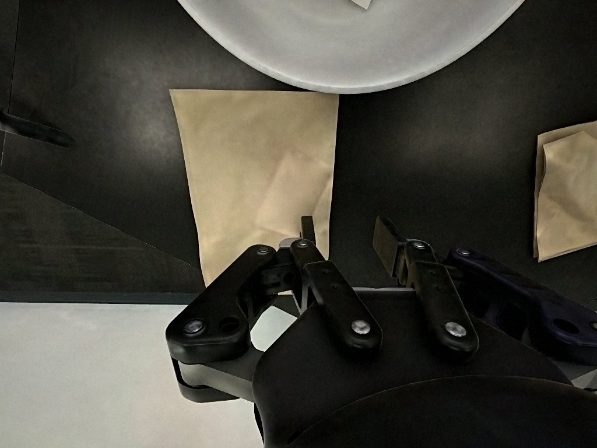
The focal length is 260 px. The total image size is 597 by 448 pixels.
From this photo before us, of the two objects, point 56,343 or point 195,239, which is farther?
point 56,343

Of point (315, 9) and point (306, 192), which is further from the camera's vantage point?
point (306, 192)

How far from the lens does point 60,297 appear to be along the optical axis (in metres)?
1.34

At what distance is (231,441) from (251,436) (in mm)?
62

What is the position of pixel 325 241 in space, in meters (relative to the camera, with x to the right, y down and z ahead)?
(0.022, 0.014, 0.210)

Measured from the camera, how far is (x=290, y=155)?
0.600 ft

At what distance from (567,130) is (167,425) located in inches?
44.73

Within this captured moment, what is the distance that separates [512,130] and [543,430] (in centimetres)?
21.4

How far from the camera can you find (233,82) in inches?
6.49

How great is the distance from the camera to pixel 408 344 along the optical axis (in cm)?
7.4

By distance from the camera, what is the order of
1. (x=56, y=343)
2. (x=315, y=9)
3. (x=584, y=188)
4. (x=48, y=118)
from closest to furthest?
(x=315, y=9)
(x=48, y=118)
(x=584, y=188)
(x=56, y=343)

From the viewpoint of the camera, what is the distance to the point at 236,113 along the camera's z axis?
0.559 feet

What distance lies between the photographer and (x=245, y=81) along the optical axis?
0.541 ft

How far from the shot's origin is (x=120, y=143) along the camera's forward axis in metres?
0.18

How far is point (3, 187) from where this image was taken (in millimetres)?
1157

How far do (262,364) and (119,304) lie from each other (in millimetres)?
1588

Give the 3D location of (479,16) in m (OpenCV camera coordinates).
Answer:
(0.079, -0.091, 0.113)
